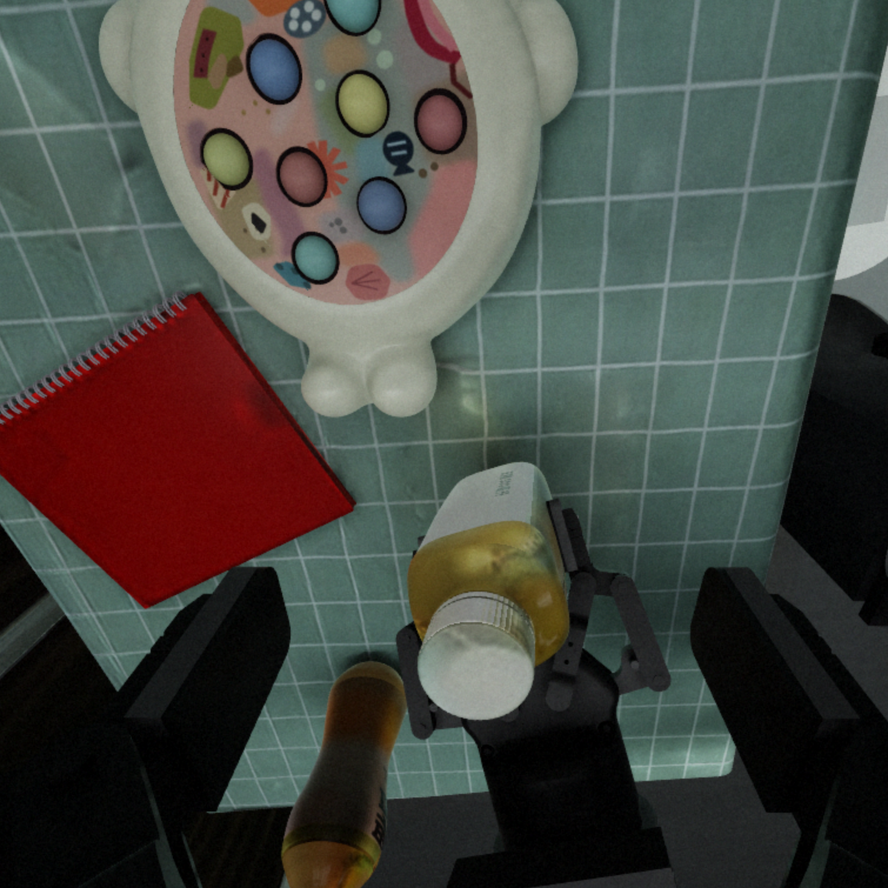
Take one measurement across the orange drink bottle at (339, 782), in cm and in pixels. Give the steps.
Actual span ≈ 5.8 cm
Edges: (309, 775), (386, 794)
Span in pixels = sqrt((386 - 309)^2 + (794 - 775)^2) = 79 px
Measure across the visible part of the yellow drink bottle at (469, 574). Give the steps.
Actual span ≈ 7.1 cm
Edges: (407, 585), (560, 558)
Span in pixels = sqrt((560 - 407)^2 + (585 - 558)^2) = 155 px
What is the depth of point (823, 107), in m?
0.274
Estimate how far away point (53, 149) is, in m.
0.285
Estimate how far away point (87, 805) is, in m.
0.058
